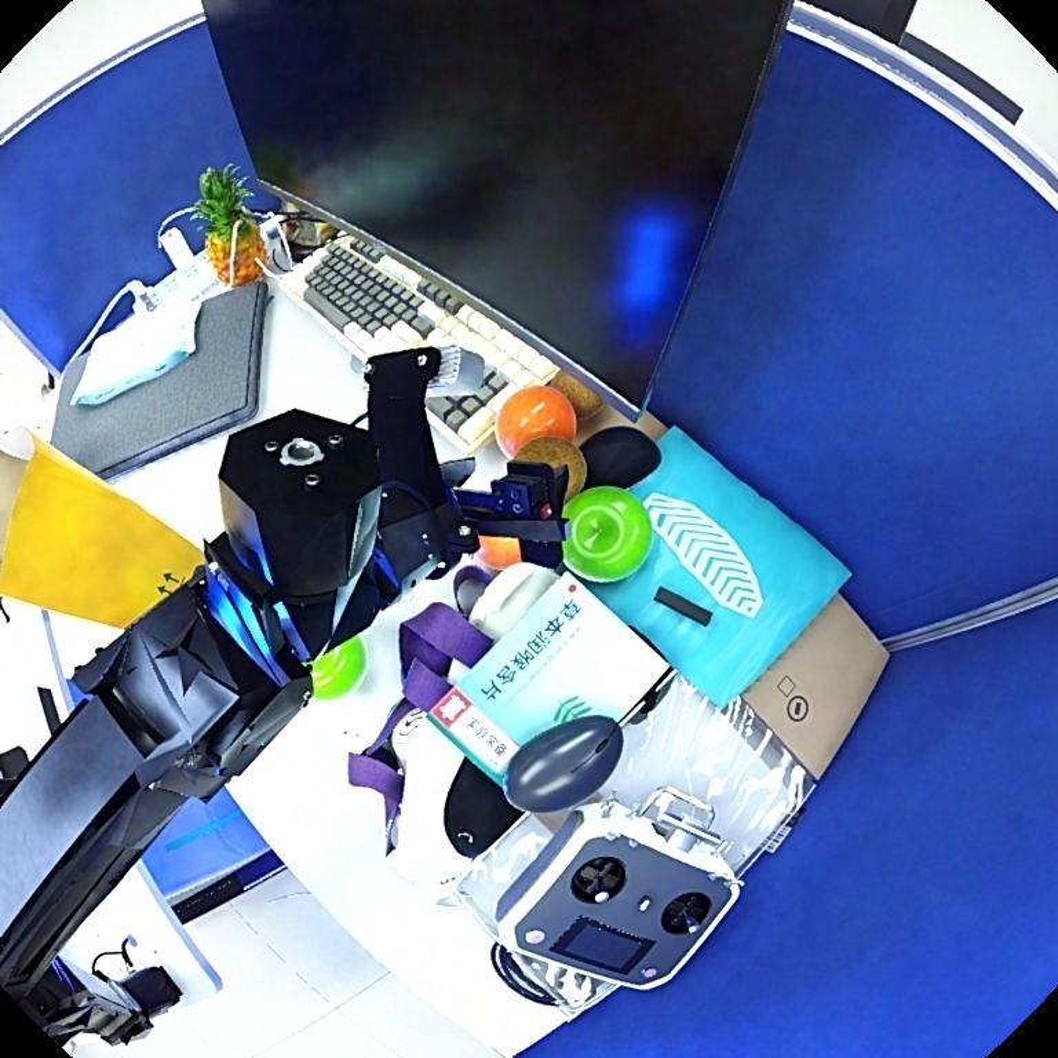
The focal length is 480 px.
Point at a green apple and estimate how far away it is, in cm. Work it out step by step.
Pixel: (627, 537)
Edge pixels: (607, 486), (607, 581)
Apparent size = 581 − 486 = 95 px
Physical size ≈ 7.5 cm
Distance from the camera = focal length × physical size ÷ apparent size = 480 × 7.5 ÷ 95 = 37.9 cm
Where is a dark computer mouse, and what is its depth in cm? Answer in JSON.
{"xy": [586, 758], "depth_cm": 28.7}
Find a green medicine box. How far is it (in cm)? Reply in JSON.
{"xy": [514, 706], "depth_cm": 32.1}
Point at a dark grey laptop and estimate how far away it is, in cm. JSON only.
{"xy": [150, 415], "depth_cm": 49.3}
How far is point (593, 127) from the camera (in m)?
0.173
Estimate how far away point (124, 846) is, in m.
0.111
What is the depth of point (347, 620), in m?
0.208
